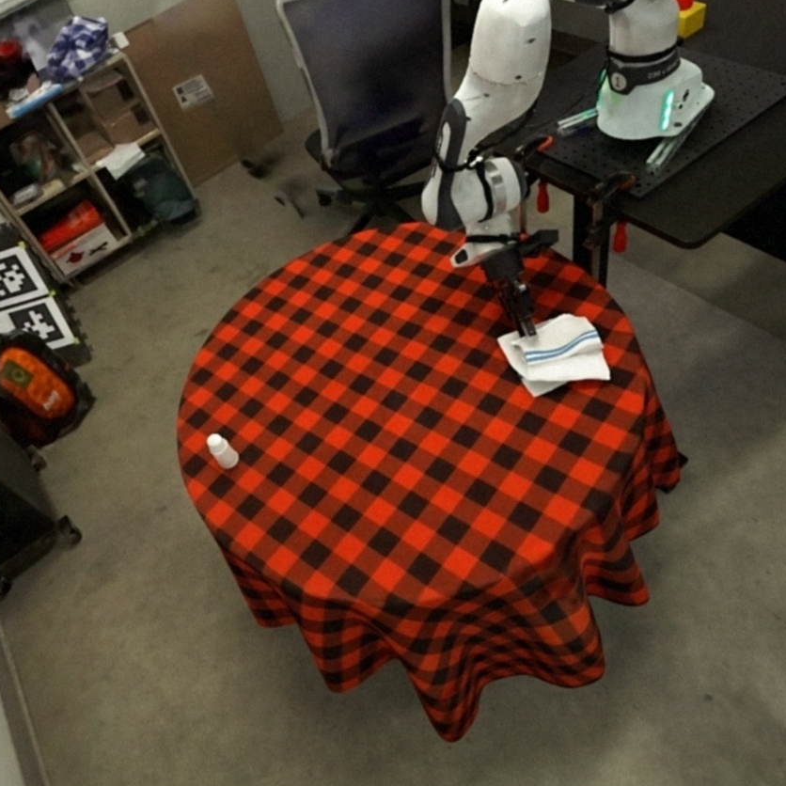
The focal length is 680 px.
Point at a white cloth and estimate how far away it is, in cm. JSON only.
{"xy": [574, 353], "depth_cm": 121.6}
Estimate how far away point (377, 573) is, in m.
1.085
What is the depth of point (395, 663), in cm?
169.3
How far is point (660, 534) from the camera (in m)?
1.734
